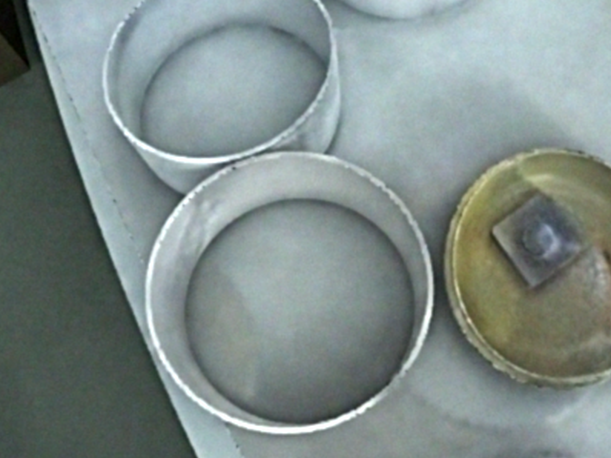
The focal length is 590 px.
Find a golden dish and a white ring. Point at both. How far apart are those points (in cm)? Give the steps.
Golden dish: pixel (542, 277), depth ~ 31.1 cm
White ring: pixel (257, 179), depth ~ 33.1 cm
Offset in the image plane ~ 17.4 cm
Depth offset = 33.1 - 31.1 = 2.0 cm
Total distance = sqrt(offset in the image plane**2 + depth offset**2) = sqrt(17.4**2 + 2.0**2) = 17.5 cm
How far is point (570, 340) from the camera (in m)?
0.30
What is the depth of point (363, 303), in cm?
33.2
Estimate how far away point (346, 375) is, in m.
0.32
